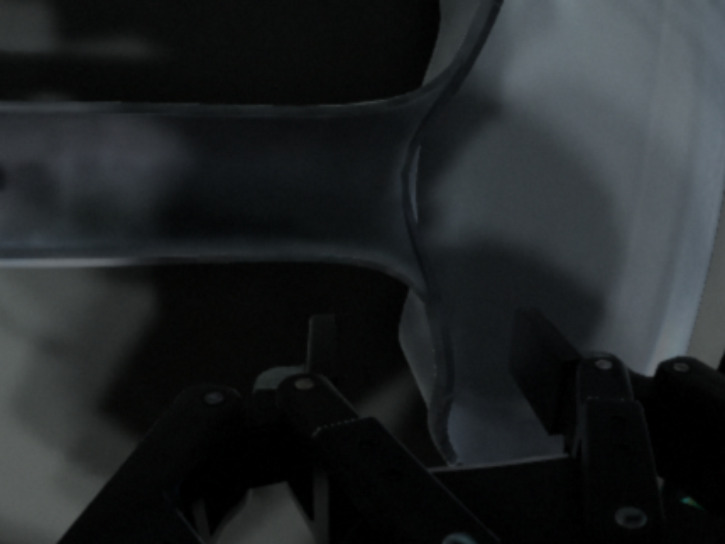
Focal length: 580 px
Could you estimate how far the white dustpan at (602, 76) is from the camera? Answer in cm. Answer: 20.8
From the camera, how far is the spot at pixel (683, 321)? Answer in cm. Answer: 26.2
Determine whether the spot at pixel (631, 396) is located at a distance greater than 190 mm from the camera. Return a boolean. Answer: false
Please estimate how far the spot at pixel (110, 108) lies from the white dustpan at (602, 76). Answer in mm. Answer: 189
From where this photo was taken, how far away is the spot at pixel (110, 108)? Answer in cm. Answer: 8.9
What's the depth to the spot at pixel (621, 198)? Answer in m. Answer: 0.230
